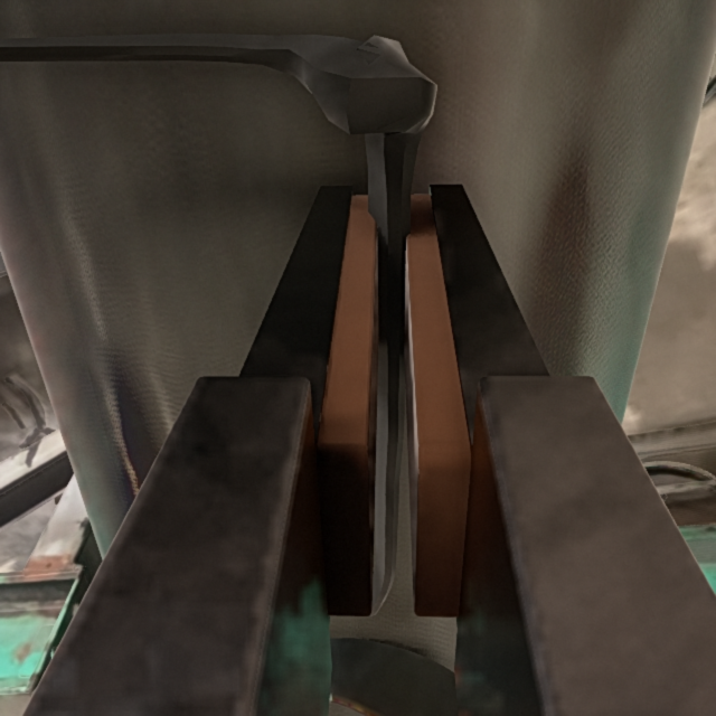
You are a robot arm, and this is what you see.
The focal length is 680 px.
Input: How far is the point at column 547, row 140 from where the picture was taken?
A: 0.31 metres B: 0.05 metres C: 0.17 metres D: 0.09 metres
Output: D: 0.09 metres
Input: distance the dark scrap strips seen at column 39, row 416 and the point at column 642, row 244
A: 0.66 metres B: 1.32 metres
Output: B: 1.32 metres
Input: How far does the camera sit from the point at column 360, row 604?
A: 0.03 metres B: 0.05 metres
Output: B: 0.05 metres
Input: Between the point at column 229, row 36 and the dark scrap strips seen at column 39, row 416, which is further from where the shot was taken?
A: the point at column 229, row 36 B: the dark scrap strips seen at column 39, row 416
Output: B: the dark scrap strips seen at column 39, row 416
Input: Measure how far the point at column 505, row 571 and the point at column 229, row 36 are from each other.
A: 0.03 metres B: 0.06 metres
Output: B: 0.06 metres
